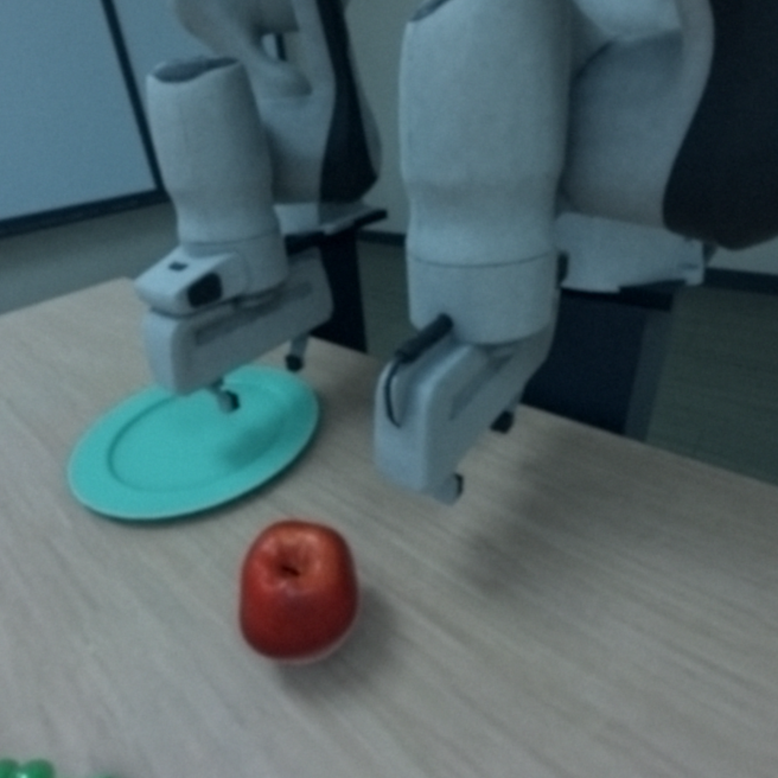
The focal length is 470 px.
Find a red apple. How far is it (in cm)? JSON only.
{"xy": [301, 612], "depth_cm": 24.6}
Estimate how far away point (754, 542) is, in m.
0.325
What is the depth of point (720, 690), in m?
0.250
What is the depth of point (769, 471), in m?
1.265
